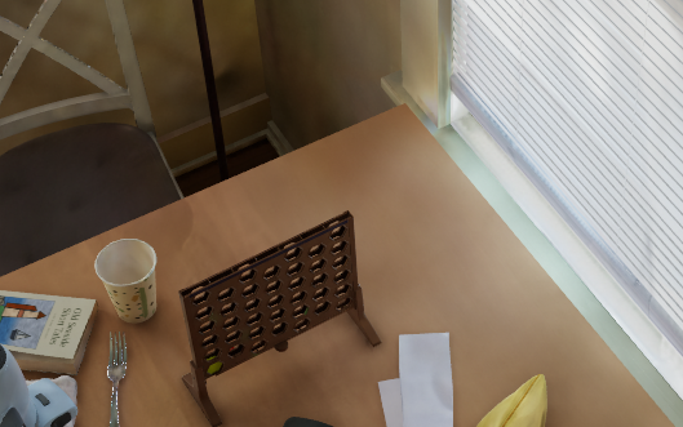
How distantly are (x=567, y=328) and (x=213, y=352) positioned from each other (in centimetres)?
51.6

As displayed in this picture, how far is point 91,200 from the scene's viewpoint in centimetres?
280.9

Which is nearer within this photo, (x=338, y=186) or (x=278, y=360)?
(x=278, y=360)

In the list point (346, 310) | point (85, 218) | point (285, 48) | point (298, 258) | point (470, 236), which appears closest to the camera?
point (298, 258)

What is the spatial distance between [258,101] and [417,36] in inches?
40.66

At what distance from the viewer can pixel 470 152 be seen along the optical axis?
2.545m

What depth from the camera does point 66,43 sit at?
311.5 centimetres

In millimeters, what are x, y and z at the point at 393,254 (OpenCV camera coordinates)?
(79, 63, 2371)

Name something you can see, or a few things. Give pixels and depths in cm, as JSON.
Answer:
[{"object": "brown game board", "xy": [195, 341], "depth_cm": 209.8}, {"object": "paper strip", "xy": [422, 361], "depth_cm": 223.4}, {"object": "paper cup", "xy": [120, 258], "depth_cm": 229.2}, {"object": "white paper", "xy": [395, 419], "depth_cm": 217.3}]

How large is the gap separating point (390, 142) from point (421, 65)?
136 mm

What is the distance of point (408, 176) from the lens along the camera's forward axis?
247.5 cm

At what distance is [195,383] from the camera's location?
2173 millimetres

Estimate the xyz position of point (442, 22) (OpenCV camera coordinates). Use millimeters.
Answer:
(155, -294, 2406)

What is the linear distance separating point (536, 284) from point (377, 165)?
342 millimetres

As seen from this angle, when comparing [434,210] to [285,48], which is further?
[285,48]

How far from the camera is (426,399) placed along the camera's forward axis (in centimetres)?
219.2

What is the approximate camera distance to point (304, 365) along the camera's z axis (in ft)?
7.362

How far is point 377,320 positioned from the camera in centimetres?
229.1
